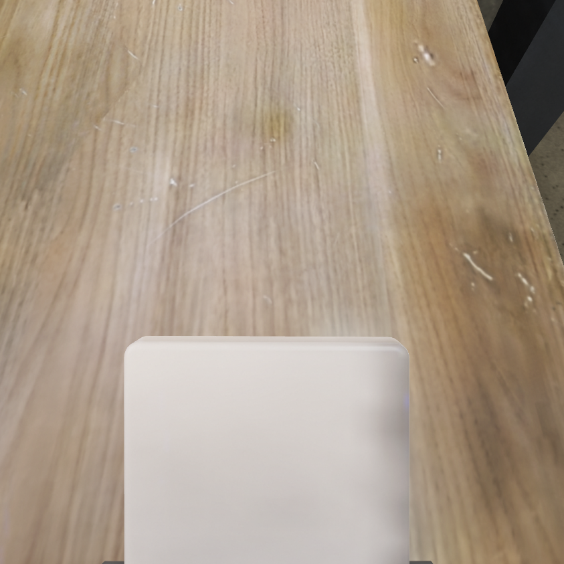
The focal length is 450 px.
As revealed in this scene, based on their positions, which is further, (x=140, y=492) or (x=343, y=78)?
(x=343, y=78)

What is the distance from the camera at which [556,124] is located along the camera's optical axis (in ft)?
4.688

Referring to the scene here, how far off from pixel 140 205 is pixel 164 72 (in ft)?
0.385

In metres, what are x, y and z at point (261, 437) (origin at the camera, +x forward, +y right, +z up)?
(0.089, -0.004, -0.029)

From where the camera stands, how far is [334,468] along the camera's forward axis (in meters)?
0.089

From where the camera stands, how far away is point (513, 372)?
0.787 ft

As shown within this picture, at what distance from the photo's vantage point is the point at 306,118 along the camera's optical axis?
0.306m

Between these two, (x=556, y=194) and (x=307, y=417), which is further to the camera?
(x=556, y=194)

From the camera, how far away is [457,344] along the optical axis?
245 millimetres

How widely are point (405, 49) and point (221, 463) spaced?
344 millimetres

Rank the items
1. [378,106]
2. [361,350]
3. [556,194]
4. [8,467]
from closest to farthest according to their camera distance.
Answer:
[361,350] < [8,467] < [378,106] < [556,194]

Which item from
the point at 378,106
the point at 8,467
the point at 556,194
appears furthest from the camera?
the point at 556,194

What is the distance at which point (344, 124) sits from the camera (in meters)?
0.304

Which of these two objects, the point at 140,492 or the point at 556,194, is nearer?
the point at 140,492

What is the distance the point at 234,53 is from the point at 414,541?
1.078ft

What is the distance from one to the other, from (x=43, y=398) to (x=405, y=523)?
202mm

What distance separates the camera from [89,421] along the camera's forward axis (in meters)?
0.229

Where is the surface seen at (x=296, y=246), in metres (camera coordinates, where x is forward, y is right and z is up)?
(0.267, 0.009, 0.022)

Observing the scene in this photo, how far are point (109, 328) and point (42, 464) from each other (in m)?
0.069

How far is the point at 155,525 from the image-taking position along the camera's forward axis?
0.091 m

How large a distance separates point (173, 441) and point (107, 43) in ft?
1.134

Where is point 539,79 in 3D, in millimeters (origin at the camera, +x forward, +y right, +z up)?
(754, 451, 354)

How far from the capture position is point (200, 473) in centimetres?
9.0
